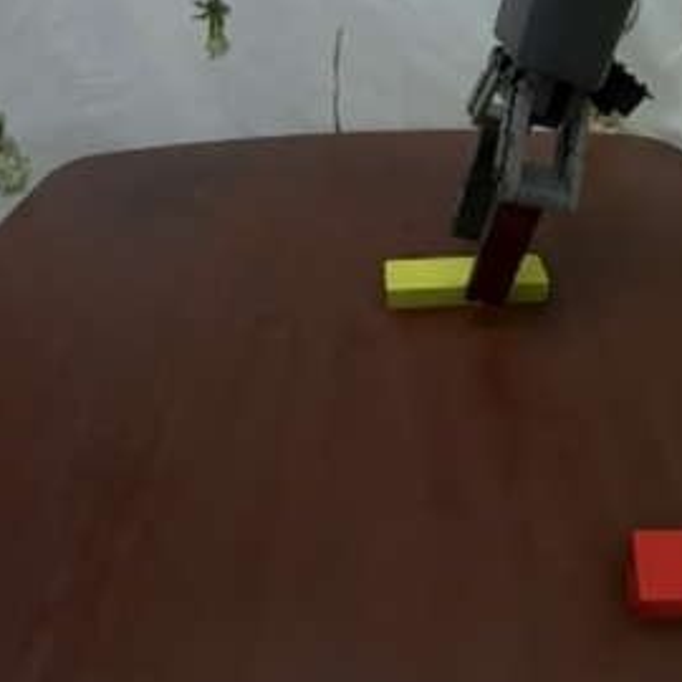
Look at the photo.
depth check: the spot at pixel 521,665 vs the long yellow block @ 420,286, which is farther
long yellow block @ 420,286

How far are the spot at pixel 501,274 and the spot at pixel 122,610 from each other in cm? Roughly is fine. Leave out the unit.
23

Could you estimate how far the red block @ 678,582 is from the camera in cm? Roughly is fine. Leave out the unit.
19

What is the direct line distance between the red block @ 678,582 and the long yellow block @ 420,286 in cm? Roughly is fine. Leave out the unit.
20

Report the depth value at the spot at pixel 418,167. (in cm) Roughly is fine. Leave out the unit.
49

Compute the depth of the spot at pixel 501,274 in camera coordinates. (in cm) Roughly is fine. Leave out the unit.
30

Estimate the real-world distance between the spot at pixel 418,167 and the spot at pixel 210,551. (in cm) Roughly is fine. Leave out the unit.
35

